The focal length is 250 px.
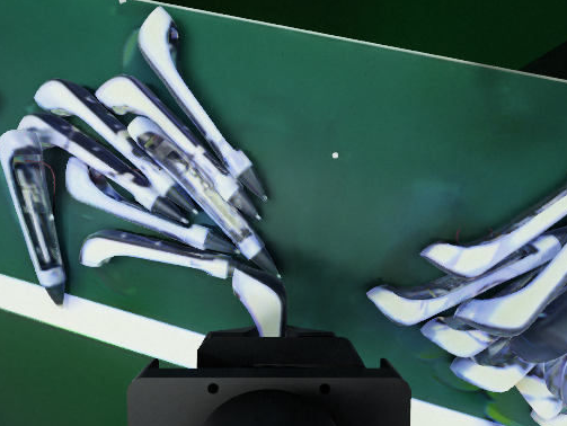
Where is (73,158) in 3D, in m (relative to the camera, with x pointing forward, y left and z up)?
(0.230, 0.198, 0.050)

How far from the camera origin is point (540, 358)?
187 mm

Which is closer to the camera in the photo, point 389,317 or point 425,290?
point 389,317

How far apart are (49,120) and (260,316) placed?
259mm

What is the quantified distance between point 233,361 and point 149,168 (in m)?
0.189

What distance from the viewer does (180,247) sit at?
0.234 m

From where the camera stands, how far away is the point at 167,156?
227 mm

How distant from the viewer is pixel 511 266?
0.202 metres

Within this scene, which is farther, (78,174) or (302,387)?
(78,174)

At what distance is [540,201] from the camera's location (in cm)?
21.7

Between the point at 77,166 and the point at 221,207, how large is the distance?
0.138m

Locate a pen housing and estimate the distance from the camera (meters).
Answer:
(268, 303), 0.156 meters

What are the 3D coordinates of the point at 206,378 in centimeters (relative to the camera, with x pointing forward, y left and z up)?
(8.3, 2.8, -5.9)

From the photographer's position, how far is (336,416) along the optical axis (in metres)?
0.084

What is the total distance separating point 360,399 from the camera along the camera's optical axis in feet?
0.277

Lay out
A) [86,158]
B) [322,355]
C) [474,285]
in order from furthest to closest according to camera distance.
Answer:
[86,158] > [474,285] > [322,355]

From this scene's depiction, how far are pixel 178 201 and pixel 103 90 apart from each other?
0.367ft

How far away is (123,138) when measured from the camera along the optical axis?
0.222 meters
